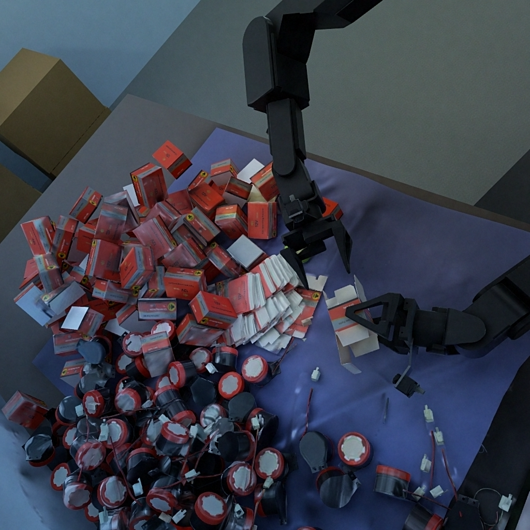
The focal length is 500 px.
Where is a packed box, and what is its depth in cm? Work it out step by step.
Pixel: (223, 312)
Edge pixels: (188, 304), (237, 318)
Apparent span = sqrt((237 - 188)^2 + (318 - 304)^2) = 51 px
Physical span ≈ 10.4 cm
Distance from the camera = focal length * physical span / apparent span = 500 * 10.4 / 51 = 102.0 cm
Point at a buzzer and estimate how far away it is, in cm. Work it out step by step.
Pixel: (357, 455)
Edge pixels: (355, 432), (356, 471)
Apparent span = sqrt((356 - 355)^2 + (471 - 432)^2) = 39 px
Physical span ≈ 6.8 cm
Distance from the camera = focal length * physical span / apparent span = 500 * 6.8 / 39 = 87.2 cm
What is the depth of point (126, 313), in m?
1.12
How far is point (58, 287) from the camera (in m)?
1.12
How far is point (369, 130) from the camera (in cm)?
218.8
